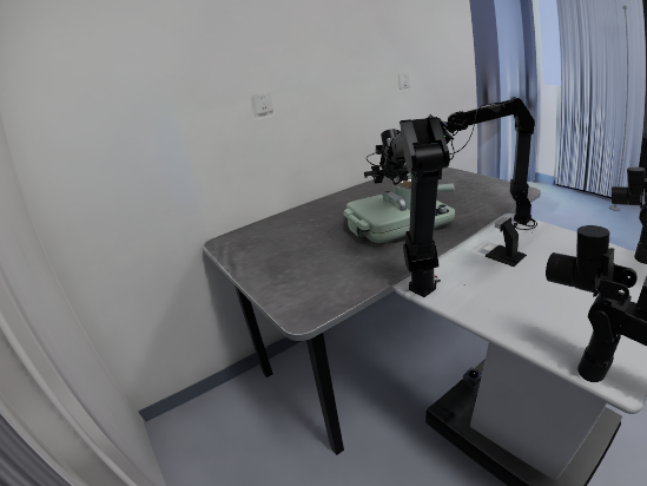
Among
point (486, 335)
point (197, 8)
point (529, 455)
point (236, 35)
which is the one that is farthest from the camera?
point (236, 35)

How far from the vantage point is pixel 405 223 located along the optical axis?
117.8 cm

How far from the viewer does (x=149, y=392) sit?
145.2 cm

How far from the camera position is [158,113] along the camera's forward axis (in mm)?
1163

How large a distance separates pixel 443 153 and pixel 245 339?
135.3 cm

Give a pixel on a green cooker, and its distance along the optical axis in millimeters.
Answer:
(390,218), 1170 millimeters

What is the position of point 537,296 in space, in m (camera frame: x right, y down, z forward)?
(0.560, 0.137, 0.812)

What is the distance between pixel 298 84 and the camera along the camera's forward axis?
146.0cm

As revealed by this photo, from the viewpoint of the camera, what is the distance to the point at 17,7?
2.308ft

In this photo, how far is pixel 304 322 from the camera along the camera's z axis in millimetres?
889

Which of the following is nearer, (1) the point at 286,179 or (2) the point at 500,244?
(2) the point at 500,244

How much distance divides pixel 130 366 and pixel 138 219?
0.66 m

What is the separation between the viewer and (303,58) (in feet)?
4.69

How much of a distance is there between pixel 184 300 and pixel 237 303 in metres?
0.26

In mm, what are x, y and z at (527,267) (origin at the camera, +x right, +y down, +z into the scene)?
(604, 69, 942)

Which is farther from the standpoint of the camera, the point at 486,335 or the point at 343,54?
the point at 343,54

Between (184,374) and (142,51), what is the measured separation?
55.41 inches

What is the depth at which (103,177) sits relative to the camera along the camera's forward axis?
3.642ft
